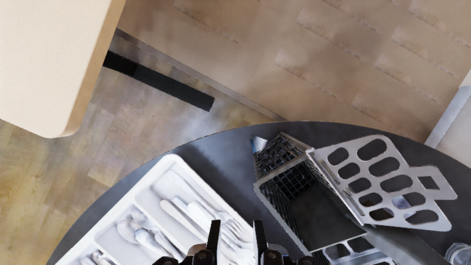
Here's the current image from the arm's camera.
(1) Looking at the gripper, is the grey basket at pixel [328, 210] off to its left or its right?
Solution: right
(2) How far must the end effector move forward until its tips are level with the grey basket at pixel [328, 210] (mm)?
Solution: roughly 93 mm
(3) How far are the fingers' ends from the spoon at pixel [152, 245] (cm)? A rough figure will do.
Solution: roughly 26 cm
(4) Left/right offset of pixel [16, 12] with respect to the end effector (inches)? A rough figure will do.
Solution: 8 in to the left
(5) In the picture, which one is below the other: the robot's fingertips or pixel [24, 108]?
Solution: the robot's fingertips
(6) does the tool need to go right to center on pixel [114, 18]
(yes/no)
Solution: no
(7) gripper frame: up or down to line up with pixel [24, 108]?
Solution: up
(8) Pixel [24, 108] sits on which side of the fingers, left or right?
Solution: left
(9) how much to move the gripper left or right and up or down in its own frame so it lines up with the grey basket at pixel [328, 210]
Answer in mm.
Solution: 117 mm to the right, 30 mm down
